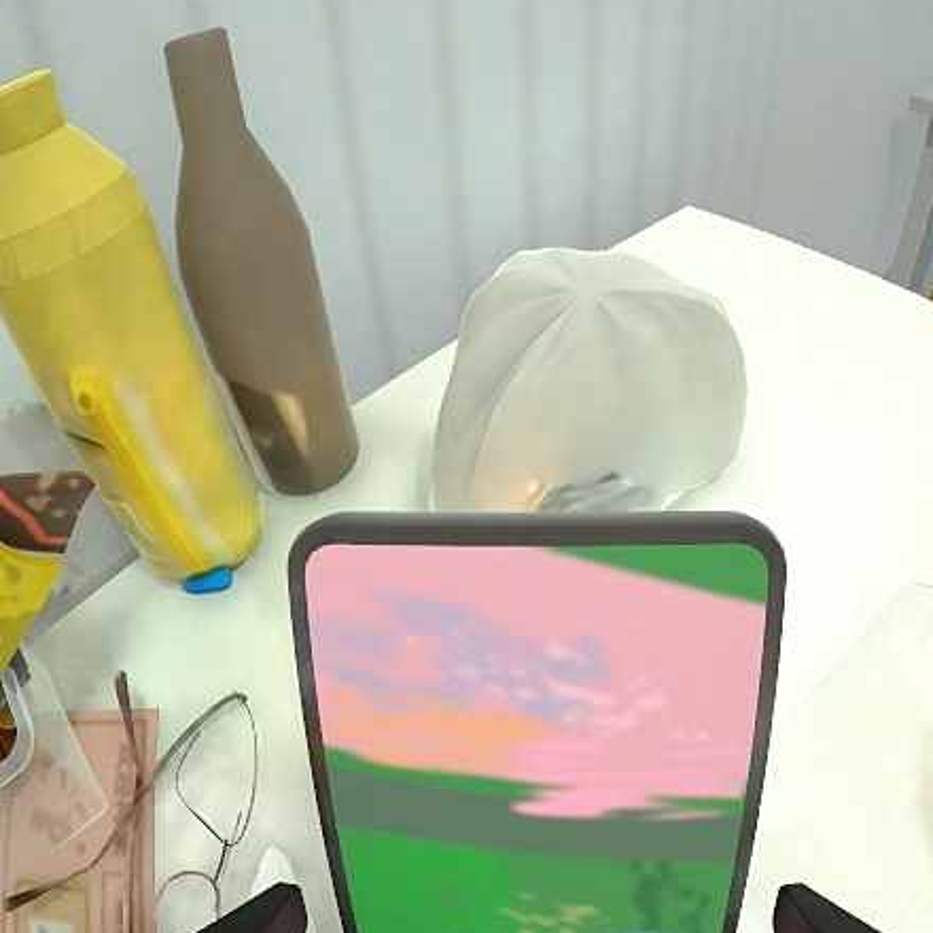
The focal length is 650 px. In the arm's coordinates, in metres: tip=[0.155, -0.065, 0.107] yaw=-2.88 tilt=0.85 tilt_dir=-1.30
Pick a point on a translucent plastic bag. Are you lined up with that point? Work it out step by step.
Translucent plastic bag: at (609, 342)
Going straight down, the gripper lands at: (540, 926)
Gap right in the picture ≈ 0.025 m
Gap up in the picture ≈ 0.182 m
Picture right, in the arm's axes = (cos(yaw), sin(yaw)) = (cos(-2.88), sin(-2.88)) = (-0.966, -0.259)
Picture up, in the arm's axes = (-sin(yaw), cos(yaw)) = (0.259, -0.966)
Move = gap right * picture right + gap up * picture up = 0.025 * (-0.966, -0.259) + 0.182 * (0.259, -0.966) = (0.023, -0.182) m
New position = tip + move = (0.155, -0.065) + (0.023, -0.182) = (0.178, -0.247) m
Length of the move = sqrt(0.023^2 + (-0.182)^2) = 0.183 m
Lined up (within 0.02 m)? 0.183 >= 0.02, so no
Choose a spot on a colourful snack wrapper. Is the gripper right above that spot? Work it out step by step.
Colourful snack wrapper: at (18, 499)
Going straight down, the gripper lands at: (540, 926)
Gap right in the picture ≈ -0.153 m
Gap up in the picture ≈ 0.087 m
Picture right, in the arm's axes = (cos(yaw), sin(yaw)) = (cos(-2.88), sin(-2.88)) = (-0.966, -0.259)
Picture up, in the arm's axes = (-sin(yaw), cos(yaw)) = (0.259, -0.966)
Move = gap right * picture right + gap up * picture up = -0.153 * (-0.966, -0.259) + 0.087 * (0.259, -0.966) = (0.170, -0.044) m
New position = tip + move = (0.155, -0.065) + (0.170, -0.044) = (0.325, -0.109) m
Length of the move = sqrt(0.170^2 + (-0.044)^2) = 0.176 m
Lined up (within 0.02 m)? 0.176 >= 0.02, so no
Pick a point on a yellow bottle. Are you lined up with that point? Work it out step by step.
Yellow bottle: at (87, 225)
Going straight down, the gripper lands at: (540, 926)
Gap right in the picture ≈ -0.139 m
Gap up in the picture ≈ 0.155 m
Picture right, in the arm's axes = (cos(yaw), sin(yaw)) = (cos(-2.88), sin(-2.88)) = (-0.966, -0.259)
Picture up, in the arm's axes = (-sin(yaw), cos(yaw)) = (0.259, -0.966)
Move = gap right * picture right + gap up * picture up = -0.139 * (-0.966, -0.259) + 0.155 * (0.259, -0.966) = (0.174, -0.114) m
New position = tip + move = (0.155, -0.065) + (0.174, -0.114) = (0.329, -0.179) m
Length of the move = sqrt(0.174^2 + (-0.114)^2) = 0.208 m
Lined up (within 0.02 m)? 0.208 >= 0.02, so no
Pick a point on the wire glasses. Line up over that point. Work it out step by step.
Wire glasses: at (128, 921)
Going straight down, the gripper lands at: (540, 926)
Gap right in the picture ≈ -0.146 m
Gap up in the picture ≈ -0.014 m
Picture right, in the arm's axes = (cos(yaw), sin(yaw)) = (cos(-2.88), sin(-2.88)) = (-0.966, -0.259)
Picture up, in the arm's axes = (-sin(yaw), cos(yaw)) = (0.259, -0.966)
Move = gap right * picture right + gap up * picture up = -0.146 * (-0.966, -0.259) + (-0.014) * (0.259, -0.966) = (0.137, 0.051) m
New position = tip + move = (0.155, -0.065) + (0.137, 0.051) = (0.292, -0.014) m
Length of the move = sqrt(0.137^2 + 0.051^2) = 0.146 m
Lined up already (within 0.02 m)? 0.146 >= 0.02, so no
